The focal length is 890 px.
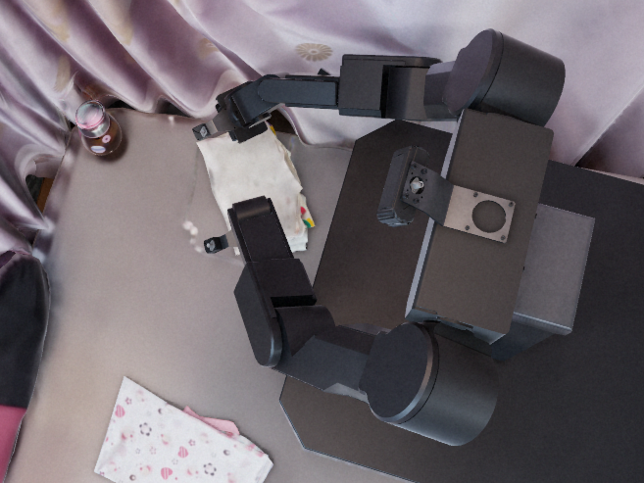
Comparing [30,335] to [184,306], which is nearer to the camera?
[30,335]

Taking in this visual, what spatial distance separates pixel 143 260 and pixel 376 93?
0.615 m

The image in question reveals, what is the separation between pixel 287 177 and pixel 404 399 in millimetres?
865

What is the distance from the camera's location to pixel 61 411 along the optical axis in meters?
1.724

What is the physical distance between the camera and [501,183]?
42.33 inches

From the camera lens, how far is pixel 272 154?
181.7 cm

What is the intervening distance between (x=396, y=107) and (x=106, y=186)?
0.678m

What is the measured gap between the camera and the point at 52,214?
1.821 meters

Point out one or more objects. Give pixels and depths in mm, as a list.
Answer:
- brown bottle (111, 135): 1792 mm

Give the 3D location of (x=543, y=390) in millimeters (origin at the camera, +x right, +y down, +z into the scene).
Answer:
(367, 246, 1514)

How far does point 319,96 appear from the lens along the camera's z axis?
5.065ft

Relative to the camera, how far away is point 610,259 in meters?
1.573

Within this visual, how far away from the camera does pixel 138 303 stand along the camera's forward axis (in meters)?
1.780

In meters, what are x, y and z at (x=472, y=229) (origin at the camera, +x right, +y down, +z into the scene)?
(0.177, -0.014, 1.057)

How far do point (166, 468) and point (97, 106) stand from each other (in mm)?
713

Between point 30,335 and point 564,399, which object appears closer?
point 564,399

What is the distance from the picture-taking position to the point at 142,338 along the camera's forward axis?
69.39 inches

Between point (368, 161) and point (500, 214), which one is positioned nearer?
point (500, 214)
